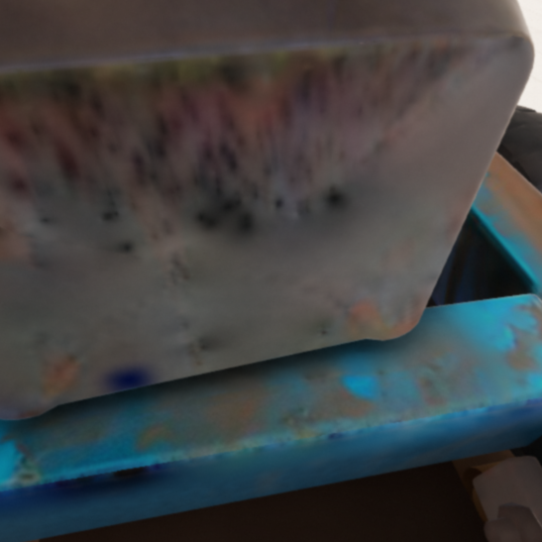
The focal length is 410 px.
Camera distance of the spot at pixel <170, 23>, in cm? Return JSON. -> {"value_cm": 7.0}
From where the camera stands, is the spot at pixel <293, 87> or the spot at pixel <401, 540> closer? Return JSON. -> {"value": "spot at pixel <293, 87>"}
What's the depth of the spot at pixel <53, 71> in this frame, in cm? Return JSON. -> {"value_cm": 6.6}
